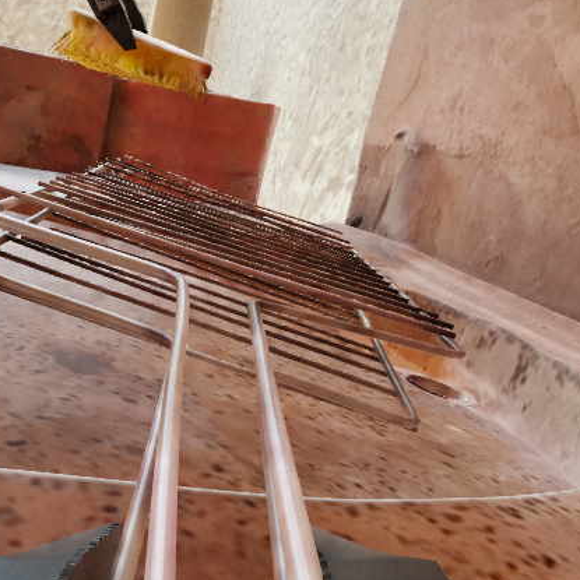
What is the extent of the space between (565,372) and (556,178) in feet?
0.589

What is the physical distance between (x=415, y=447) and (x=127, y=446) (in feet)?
0.506

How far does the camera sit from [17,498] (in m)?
0.150

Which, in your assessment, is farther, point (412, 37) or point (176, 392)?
point (412, 37)

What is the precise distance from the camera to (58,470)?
19.6 cm

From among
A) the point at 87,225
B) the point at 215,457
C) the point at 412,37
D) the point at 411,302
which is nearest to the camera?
the point at 215,457

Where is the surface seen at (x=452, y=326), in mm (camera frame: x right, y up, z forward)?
(58, -13, 279)

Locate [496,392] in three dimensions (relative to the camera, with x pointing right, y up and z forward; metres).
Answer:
(0.125, -0.062, 0.474)

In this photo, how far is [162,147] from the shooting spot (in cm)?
86.0

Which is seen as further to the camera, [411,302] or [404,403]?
[411,302]

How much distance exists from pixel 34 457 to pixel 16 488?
47 mm

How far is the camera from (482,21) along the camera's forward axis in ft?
2.170

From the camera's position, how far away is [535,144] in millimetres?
576

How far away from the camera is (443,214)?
0.676 metres

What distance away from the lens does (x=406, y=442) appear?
344 millimetres

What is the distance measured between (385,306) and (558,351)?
226mm

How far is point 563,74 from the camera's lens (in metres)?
0.559
